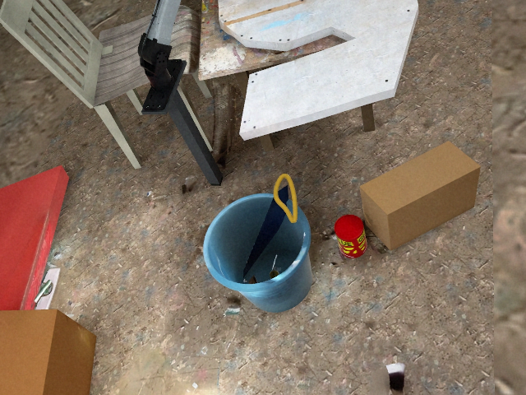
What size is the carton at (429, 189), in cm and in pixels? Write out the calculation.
True size ≈ 37.8 cm
Opposite edges: (365, 223), (478, 164)
Apparent size = √((478 − 365)² + (223 − 164)²) = 127 px
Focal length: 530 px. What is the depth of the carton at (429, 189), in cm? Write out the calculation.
Depth = focal length × true size / apparent size = 530 × 37.8 / 127 = 157.7 cm
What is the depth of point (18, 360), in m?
1.521
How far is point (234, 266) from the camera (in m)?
1.682
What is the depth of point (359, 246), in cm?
163.7
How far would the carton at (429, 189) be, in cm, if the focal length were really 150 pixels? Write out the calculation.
Depth = focal length × true size / apparent size = 150 × 37.8 / 127 = 44.6 cm
